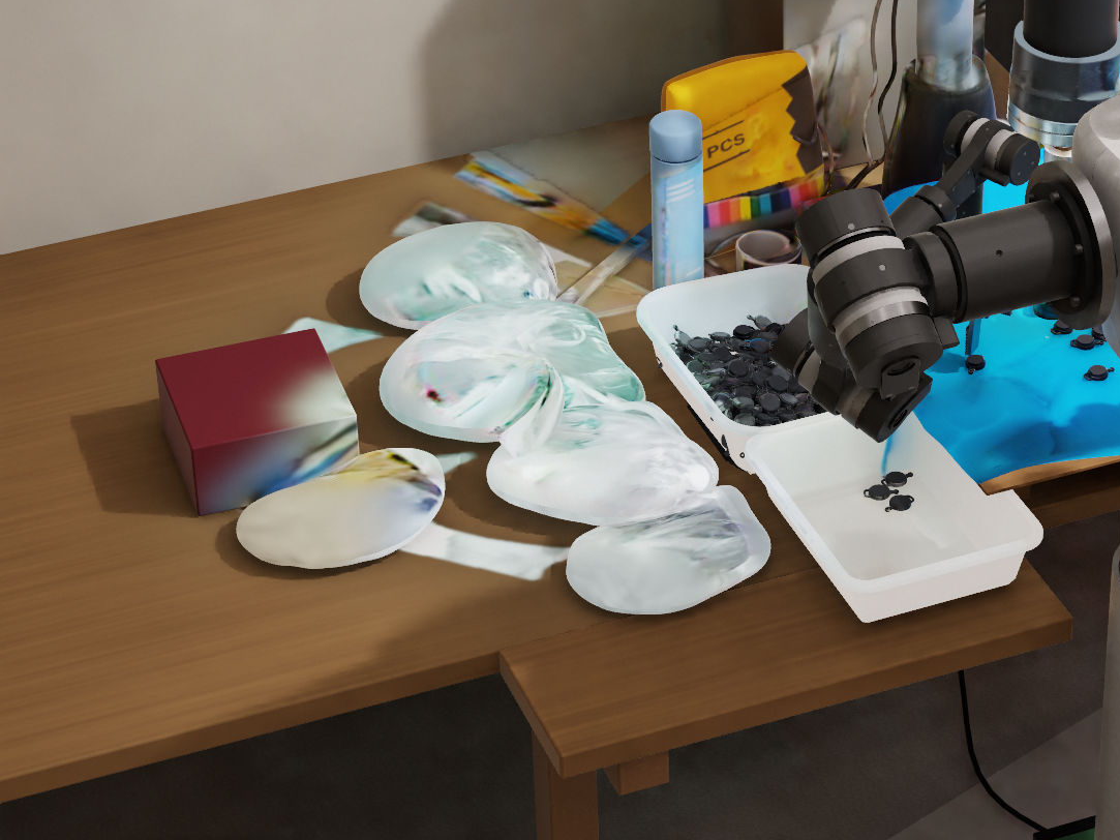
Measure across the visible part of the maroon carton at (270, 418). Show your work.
True span ≈ 23.4 cm
Edges: (168, 439), (350, 403)
Span in pixels = √((350 − 168)² + (439 − 403)²) = 186 px
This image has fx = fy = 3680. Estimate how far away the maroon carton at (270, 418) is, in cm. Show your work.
Distance from the camera = focal length × true span / span in pixels = 3680 × 23.4 / 186 = 463.0 cm
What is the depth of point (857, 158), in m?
4.98
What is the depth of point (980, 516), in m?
4.27
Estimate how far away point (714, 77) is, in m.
4.71
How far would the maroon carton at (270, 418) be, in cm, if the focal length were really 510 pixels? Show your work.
Distance from the camera = focal length × true span / span in pixels = 510 × 23.4 / 186 = 64.2 cm
